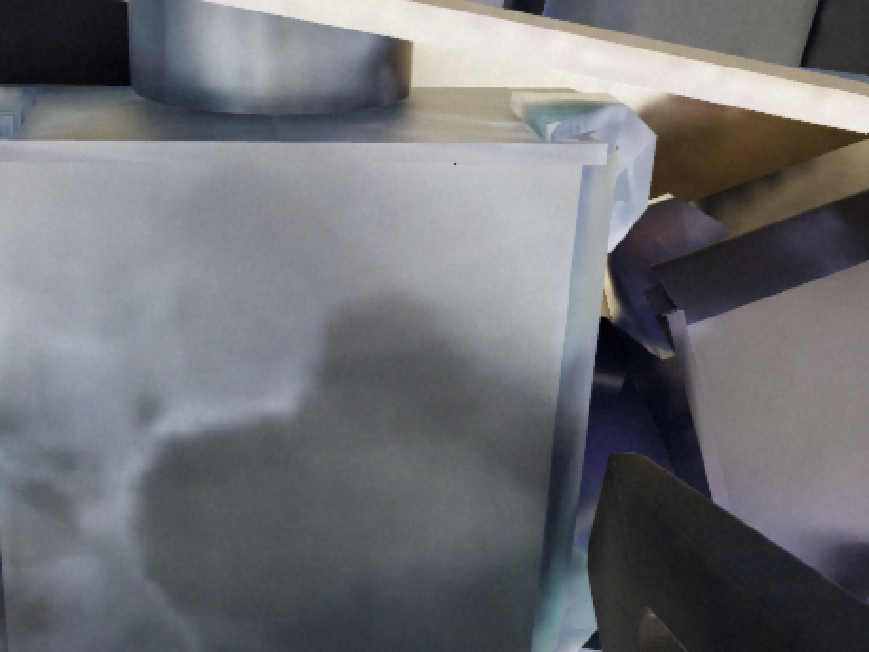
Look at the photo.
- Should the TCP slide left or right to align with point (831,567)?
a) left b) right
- b
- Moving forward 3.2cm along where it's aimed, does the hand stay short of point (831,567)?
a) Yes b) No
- b
